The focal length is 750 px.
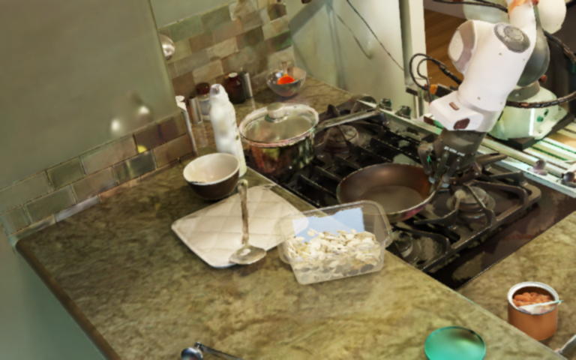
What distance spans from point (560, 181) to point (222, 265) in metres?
0.83

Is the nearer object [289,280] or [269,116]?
[289,280]

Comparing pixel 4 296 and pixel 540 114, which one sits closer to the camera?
pixel 4 296

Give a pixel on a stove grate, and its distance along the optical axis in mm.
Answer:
[517,181], 1656 mm

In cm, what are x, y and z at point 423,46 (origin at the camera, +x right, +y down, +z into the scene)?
(49.0, -48.2, 273.3)

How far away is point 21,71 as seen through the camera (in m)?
1.40

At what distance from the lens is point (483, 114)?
52.02 inches

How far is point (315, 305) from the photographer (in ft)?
3.98

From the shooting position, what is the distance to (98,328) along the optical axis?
1242mm

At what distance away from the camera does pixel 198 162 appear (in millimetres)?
1540

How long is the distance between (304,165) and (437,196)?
1.038ft

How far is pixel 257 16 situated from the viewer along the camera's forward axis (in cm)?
226.3

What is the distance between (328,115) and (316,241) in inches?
32.41

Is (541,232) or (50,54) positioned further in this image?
(541,232)

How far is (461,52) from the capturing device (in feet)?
4.38

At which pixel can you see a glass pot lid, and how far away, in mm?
(284, 120), 1753 mm

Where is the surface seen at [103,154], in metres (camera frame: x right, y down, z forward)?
(-0.379, -0.052, 1.547)

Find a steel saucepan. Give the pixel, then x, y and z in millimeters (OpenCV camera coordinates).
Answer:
(282, 156), at (-13, -54, 1739)

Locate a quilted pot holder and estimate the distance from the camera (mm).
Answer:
(217, 232), 1406 mm

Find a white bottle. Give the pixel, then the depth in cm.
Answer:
[227,134], 152.4 cm

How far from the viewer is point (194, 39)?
7.075 ft

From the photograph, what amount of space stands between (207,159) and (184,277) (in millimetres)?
310
